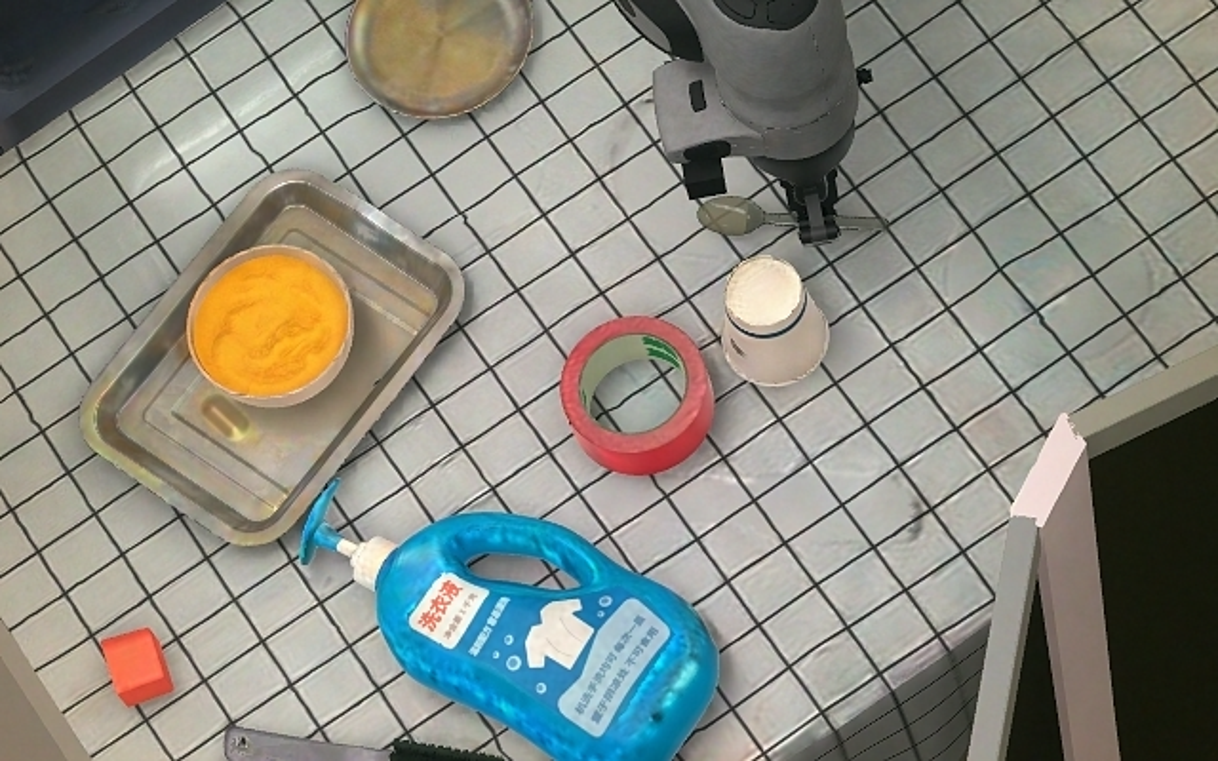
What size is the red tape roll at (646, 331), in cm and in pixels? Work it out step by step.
Physical span ≈ 10.8 cm
Edges: (611, 320), (662, 471)
Span in the image = √((662 − 611)² + (471 − 320)²) = 159 px
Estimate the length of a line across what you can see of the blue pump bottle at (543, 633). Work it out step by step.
Physical span ≈ 30.8 cm
Edges: (314, 504), (698, 721)
Span in the image = √((698 − 314)² + (721 − 504)²) = 441 px
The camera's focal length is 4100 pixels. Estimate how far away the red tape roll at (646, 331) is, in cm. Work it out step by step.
Depth = focal length × physical span ÷ span in the image = 4100 × 10.8 ÷ 159 = 278.5 cm
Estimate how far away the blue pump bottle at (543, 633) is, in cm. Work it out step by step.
Depth = focal length × physical span ÷ span in the image = 4100 × 30.8 ÷ 441 = 286.3 cm
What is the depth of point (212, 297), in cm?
281.4
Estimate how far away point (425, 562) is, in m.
2.70
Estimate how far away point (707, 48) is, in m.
2.56
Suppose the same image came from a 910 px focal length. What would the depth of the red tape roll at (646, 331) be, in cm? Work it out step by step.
Depth = focal length × physical span ÷ span in the image = 910 × 10.8 ÷ 159 = 61.8 cm
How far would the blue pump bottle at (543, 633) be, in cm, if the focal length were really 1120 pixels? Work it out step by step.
Depth = focal length × physical span ÷ span in the image = 1120 × 30.8 ÷ 441 = 78.2 cm
